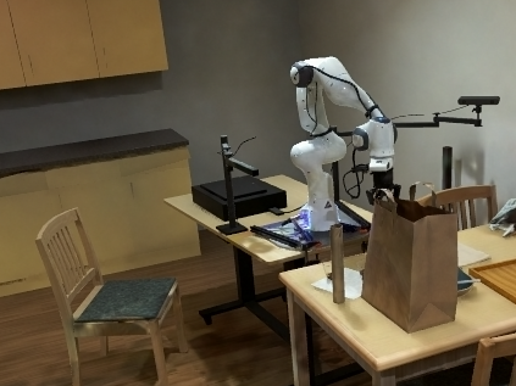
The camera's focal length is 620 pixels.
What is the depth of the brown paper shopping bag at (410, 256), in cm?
200.5
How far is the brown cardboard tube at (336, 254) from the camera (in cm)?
217.0
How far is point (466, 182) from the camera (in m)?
3.426
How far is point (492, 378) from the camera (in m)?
2.203
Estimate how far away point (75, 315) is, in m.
3.010
